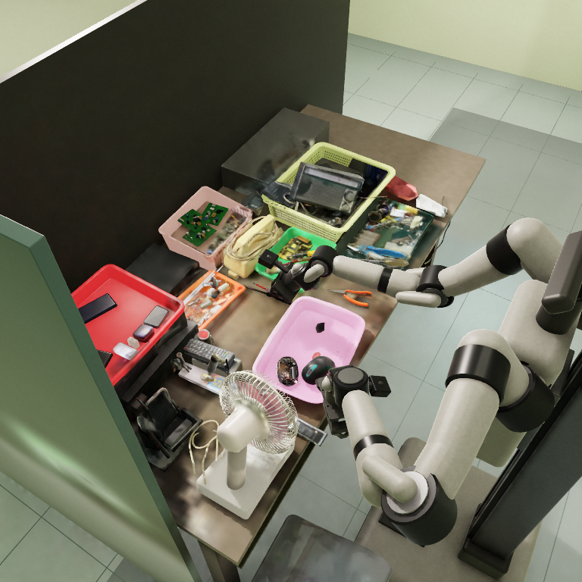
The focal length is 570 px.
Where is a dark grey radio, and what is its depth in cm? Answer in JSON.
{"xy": [310, 179], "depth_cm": 174.8}
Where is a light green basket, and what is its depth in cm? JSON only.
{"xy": [338, 154], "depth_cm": 200.9}
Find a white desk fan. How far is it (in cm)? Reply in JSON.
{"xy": [261, 420], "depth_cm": 117.9}
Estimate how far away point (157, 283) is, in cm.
166.3
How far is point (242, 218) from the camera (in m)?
1.809
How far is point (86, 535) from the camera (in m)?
1.915
